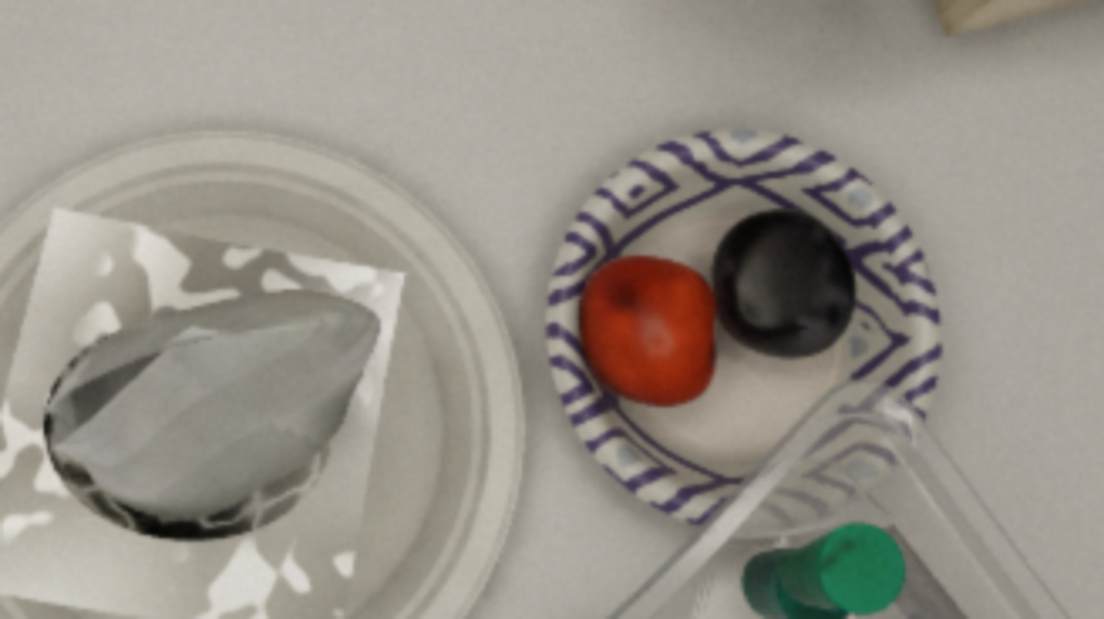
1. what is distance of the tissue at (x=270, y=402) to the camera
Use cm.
43.8 cm
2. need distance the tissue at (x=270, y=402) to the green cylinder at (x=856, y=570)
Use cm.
20.2 cm
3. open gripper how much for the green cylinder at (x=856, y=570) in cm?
2.8 cm
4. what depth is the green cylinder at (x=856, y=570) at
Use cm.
51.4 cm
